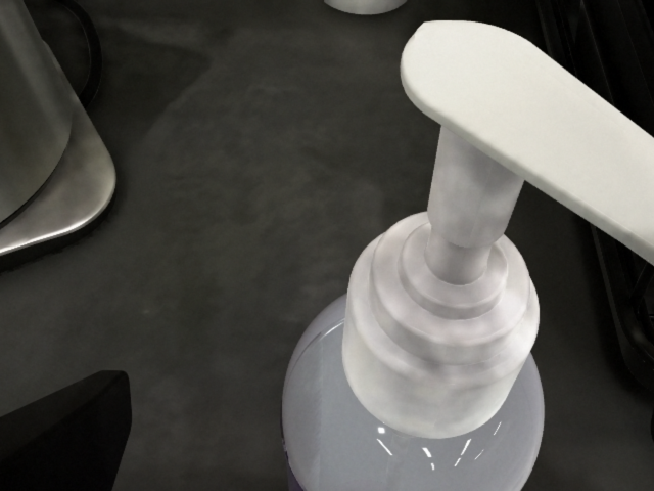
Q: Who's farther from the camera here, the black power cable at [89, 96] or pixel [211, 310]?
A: the black power cable at [89, 96]
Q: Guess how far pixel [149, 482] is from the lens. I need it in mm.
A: 246 millimeters
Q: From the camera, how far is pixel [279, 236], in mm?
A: 314 millimeters
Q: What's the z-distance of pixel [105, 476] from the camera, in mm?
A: 98 millimeters
